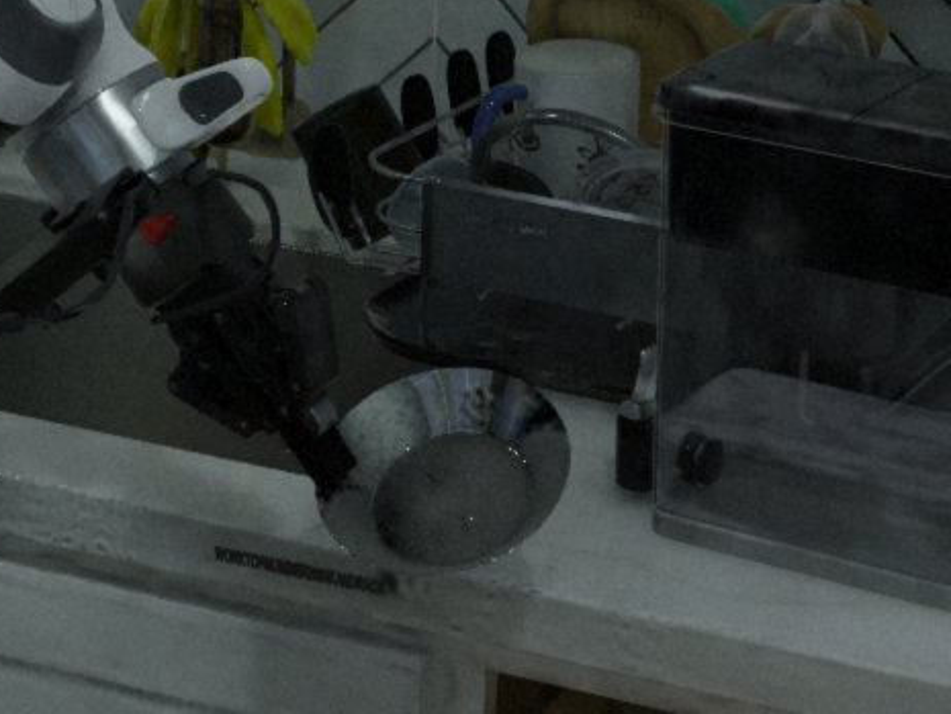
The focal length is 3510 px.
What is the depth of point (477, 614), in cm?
187.6
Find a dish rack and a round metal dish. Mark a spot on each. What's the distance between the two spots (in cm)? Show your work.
Dish rack: pixel (571, 301), depth ≈ 210.2 cm
Round metal dish: pixel (428, 469), depth ≈ 181.8 cm
Gap in the image plane ≈ 11.8 cm
Depth gap = 210.2 - 181.8 = 28.4 cm
Straight-line distance = √(gap in the image plane² + depth gap²) = √(11.8² + 28.4²) = 30.8 cm
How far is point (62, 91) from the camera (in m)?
1.733
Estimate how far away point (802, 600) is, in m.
1.855
